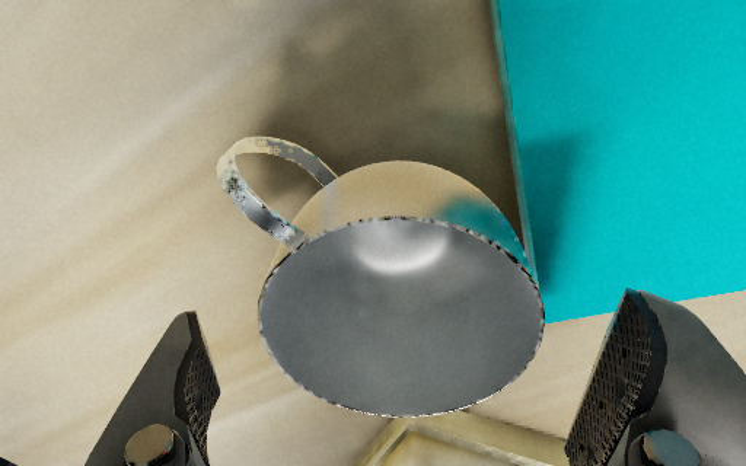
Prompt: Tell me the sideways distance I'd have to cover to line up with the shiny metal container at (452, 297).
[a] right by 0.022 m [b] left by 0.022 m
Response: a

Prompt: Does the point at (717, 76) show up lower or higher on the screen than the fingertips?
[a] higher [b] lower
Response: a

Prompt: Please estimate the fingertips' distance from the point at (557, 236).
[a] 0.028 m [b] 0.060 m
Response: b

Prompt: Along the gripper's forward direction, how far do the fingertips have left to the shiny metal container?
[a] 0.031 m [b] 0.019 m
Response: a

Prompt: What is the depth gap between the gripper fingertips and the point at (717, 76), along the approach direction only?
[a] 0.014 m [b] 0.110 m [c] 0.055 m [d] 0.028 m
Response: d

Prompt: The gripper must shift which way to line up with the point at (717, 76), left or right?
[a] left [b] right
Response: b

